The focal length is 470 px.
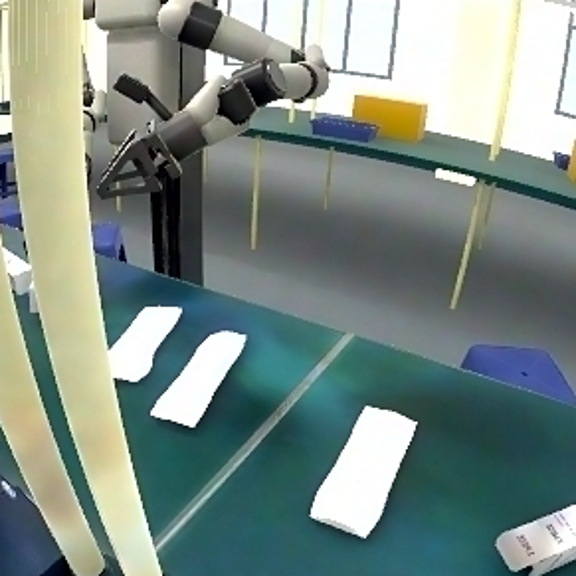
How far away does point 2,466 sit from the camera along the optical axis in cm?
42.0

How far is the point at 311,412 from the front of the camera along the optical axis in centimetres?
54.8

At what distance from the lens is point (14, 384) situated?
8.39 inches

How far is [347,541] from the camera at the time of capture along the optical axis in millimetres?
389

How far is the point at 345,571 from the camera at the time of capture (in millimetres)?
360

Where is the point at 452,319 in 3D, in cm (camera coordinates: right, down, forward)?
(82.0, 15.4, 225.8)

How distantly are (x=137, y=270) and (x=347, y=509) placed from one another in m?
0.613

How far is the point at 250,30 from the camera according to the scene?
31.47 inches

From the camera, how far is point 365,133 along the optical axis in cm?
228.8

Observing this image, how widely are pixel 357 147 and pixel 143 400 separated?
6.345 feet

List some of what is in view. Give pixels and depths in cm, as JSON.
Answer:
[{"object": "white packet", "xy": [347, 495], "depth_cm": 41.2}]

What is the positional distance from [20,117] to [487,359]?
1237 millimetres

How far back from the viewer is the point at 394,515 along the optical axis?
41.7 centimetres

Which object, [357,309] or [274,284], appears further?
[274,284]

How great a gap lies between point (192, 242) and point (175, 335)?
2.100ft

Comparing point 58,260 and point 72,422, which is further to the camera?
point 72,422

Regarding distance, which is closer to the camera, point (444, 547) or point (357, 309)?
point (444, 547)

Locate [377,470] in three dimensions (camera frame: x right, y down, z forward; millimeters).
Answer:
(90, 183, 445)
